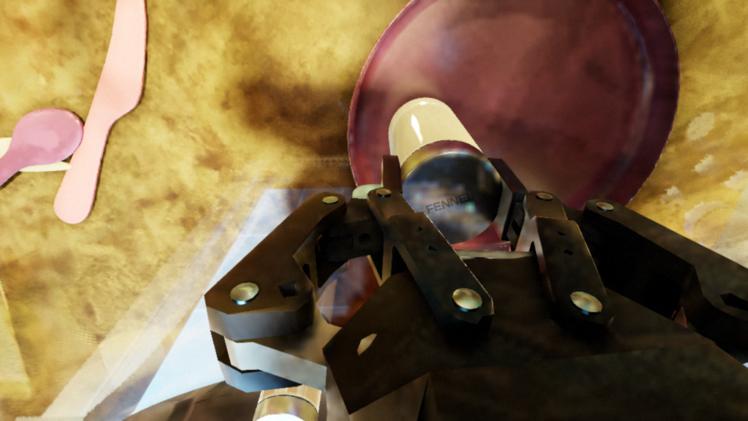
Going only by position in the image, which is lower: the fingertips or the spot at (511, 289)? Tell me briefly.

The spot at (511, 289) is lower in the image.

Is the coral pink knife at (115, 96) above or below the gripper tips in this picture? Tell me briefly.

In the picture, the coral pink knife at (115, 96) is above the gripper tips.

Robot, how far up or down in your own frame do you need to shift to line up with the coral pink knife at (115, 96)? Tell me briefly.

That's 22mm up, gripper frame.

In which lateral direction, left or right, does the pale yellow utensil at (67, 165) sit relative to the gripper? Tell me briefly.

I'd say left.

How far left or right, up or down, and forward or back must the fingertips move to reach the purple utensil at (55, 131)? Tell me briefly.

231mm left, 1mm up and 68mm forward to get there.

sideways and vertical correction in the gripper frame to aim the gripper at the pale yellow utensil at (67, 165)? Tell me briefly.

Go 236mm left and 24mm down.

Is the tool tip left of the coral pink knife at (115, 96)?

Nope.

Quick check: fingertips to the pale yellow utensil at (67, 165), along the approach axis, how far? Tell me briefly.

70mm or so.

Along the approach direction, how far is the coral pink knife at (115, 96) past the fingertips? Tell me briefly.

Roughly 70mm ahead of the tips.

